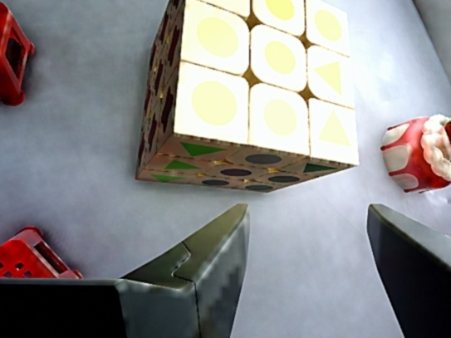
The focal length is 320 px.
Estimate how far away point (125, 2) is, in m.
0.211
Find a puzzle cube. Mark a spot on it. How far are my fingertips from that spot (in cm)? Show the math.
Where the fingertips would meet: pixel (307, 218), depth ~ 11.0 cm
Puzzle cube: pixel (239, 100), depth ~ 12.8 cm
Ahead = object depth - fingertip depth = 12.8 - 11.0 = 1.8 cm
Right of the fingertips ~ -2.5 cm
Down from the fingertips ~ -4.3 cm
Distance = sqrt(ahead**2 + right**2 + down**2) = sqrt(1.8**2 + (-2.5)**2 + (-4.3)**2) = 5.3 cm
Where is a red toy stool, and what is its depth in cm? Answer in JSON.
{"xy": [40, 266], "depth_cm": 12.2}
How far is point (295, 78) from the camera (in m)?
0.146
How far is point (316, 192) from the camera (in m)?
0.245
